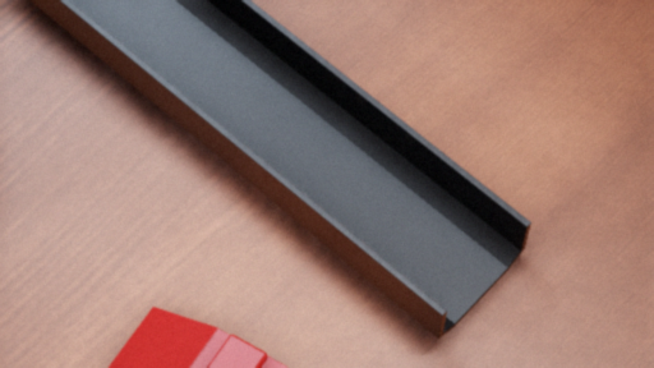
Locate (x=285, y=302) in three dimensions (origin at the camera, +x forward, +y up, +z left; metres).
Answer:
(0.819, -0.049, 0.017)

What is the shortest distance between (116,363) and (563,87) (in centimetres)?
23.3

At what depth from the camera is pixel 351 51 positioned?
0.873 metres

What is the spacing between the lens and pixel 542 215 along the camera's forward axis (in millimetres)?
839

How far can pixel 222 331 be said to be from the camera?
785mm

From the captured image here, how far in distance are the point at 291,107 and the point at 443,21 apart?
0.083 m

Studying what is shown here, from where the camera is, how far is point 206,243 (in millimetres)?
830

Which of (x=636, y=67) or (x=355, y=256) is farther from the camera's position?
(x=636, y=67)

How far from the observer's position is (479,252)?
826mm

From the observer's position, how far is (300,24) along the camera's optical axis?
879 millimetres

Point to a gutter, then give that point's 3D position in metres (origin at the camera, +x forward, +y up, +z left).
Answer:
(279,93), at (0.859, 0.039, 0.021)

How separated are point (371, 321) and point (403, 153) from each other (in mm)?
75

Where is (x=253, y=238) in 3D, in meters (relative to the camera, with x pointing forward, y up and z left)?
(0.832, -0.023, 0.031)

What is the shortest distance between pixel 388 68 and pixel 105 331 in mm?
174

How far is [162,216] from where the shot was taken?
2.742 feet

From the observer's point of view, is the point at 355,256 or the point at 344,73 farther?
the point at 344,73

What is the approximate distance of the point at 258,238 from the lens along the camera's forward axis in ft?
2.729
